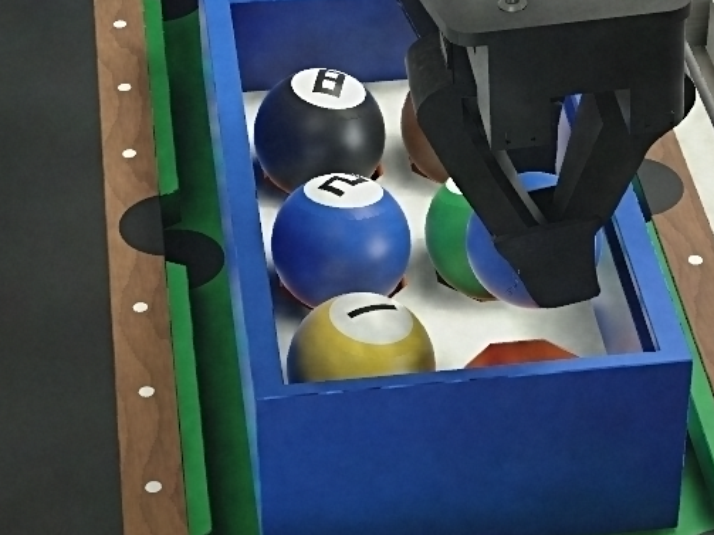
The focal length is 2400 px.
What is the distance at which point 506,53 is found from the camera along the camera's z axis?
404 millimetres

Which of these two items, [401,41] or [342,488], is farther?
[401,41]

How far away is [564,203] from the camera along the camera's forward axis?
1.600 ft

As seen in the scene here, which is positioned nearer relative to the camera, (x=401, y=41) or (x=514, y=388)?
(x=514, y=388)

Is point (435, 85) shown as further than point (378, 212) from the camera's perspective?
No

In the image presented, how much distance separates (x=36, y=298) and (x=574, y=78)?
0.41 metres

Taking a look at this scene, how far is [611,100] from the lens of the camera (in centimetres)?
46.4

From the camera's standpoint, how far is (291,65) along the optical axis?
644mm

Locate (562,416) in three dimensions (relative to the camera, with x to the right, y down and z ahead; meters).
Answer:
(0.043, 0.031, 0.505)

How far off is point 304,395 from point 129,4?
0.22 meters

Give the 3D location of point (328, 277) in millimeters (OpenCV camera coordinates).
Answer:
(-7, 2, 565)

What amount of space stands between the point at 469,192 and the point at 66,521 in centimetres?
27.6

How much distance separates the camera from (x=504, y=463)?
51.1cm

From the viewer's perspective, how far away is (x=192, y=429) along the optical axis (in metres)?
0.54

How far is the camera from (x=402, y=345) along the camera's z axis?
0.53m

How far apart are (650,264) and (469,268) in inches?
2.32

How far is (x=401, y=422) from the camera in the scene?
0.50m
